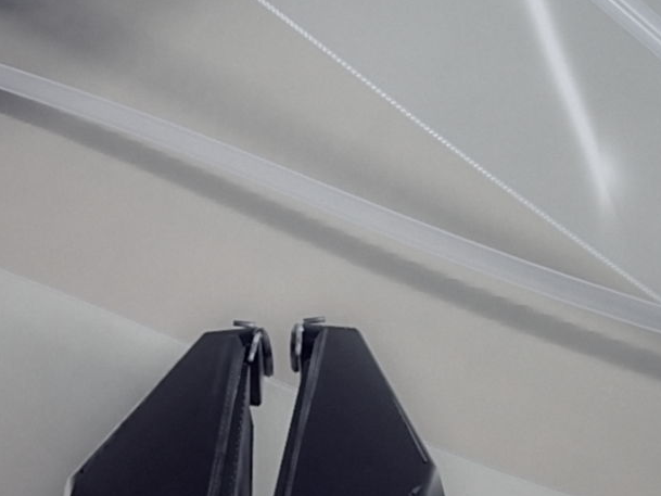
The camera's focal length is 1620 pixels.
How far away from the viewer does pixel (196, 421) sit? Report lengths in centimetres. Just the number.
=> 8.6
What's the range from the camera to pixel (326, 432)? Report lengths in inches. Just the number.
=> 3.3
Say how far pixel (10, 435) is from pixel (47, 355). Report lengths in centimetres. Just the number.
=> 0.7
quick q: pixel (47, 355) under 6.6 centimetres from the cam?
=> No
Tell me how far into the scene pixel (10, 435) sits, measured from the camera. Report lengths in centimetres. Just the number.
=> 12.6
